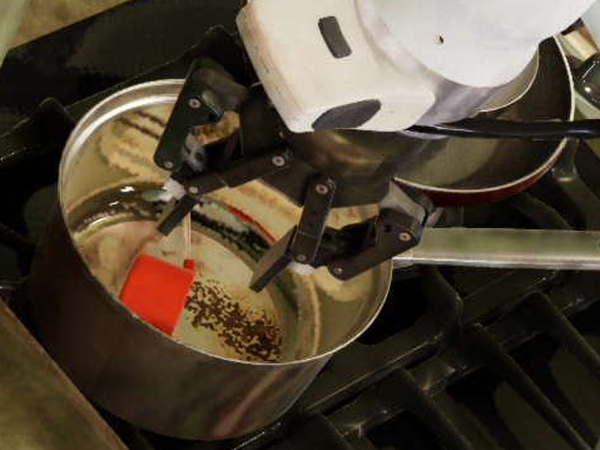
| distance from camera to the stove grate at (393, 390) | 1.73 metres |
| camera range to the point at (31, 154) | 1.77 metres |
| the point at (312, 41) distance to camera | 1.44 metres |
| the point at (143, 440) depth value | 1.64 metres |
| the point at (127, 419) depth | 1.63 metres |
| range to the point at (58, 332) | 1.62 metres |
